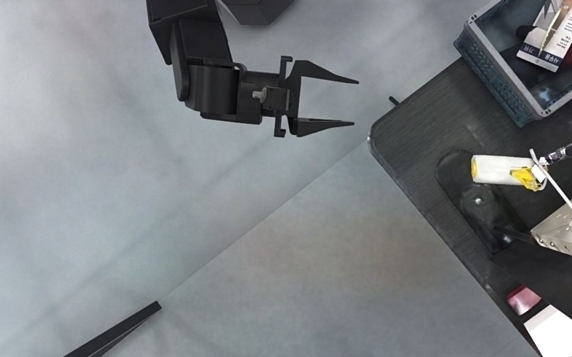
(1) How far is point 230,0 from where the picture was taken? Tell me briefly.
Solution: The distance between the lens and point 230,0 is 1694 millimeters.
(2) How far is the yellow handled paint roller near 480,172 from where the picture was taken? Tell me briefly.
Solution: The distance between the lens and the yellow handled paint roller near 480,172 is 889 millimeters.
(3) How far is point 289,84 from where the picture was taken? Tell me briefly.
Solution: The distance between the lens and point 289,84 is 787 millimeters.
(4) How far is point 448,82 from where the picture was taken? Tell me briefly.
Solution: The distance between the lens and point 448,82 is 1146 millimeters.
